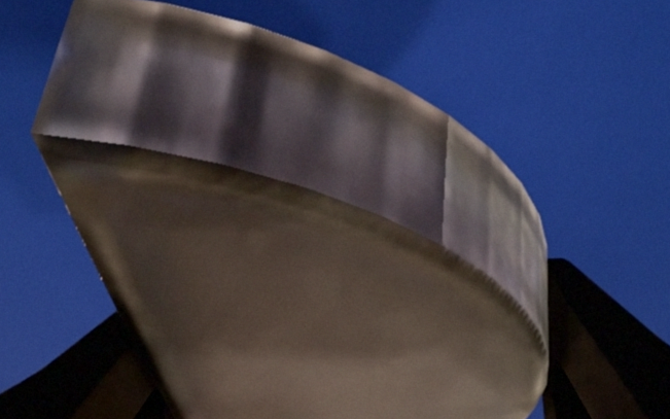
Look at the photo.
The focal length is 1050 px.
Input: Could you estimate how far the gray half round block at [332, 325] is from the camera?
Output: Approximately 0.114 m.
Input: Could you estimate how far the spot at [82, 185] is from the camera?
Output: Approximately 0.093 m.
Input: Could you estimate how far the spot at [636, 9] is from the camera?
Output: Approximately 0.166 m.
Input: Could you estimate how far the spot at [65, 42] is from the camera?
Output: Approximately 0.095 m.
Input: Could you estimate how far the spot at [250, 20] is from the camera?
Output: Approximately 0.172 m.
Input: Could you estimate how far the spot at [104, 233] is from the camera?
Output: Approximately 0.100 m.
